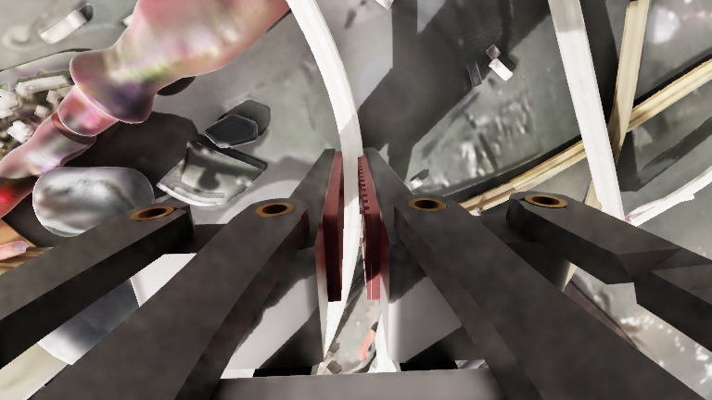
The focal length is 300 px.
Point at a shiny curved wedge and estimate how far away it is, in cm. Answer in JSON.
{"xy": [226, 178], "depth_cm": 13.8}
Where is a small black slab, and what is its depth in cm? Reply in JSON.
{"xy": [224, 131], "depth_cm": 12.9}
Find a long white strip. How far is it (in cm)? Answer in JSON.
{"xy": [576, 59], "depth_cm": 11.8}
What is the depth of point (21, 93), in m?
0.121
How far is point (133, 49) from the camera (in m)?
0.100
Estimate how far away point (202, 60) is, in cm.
10.5
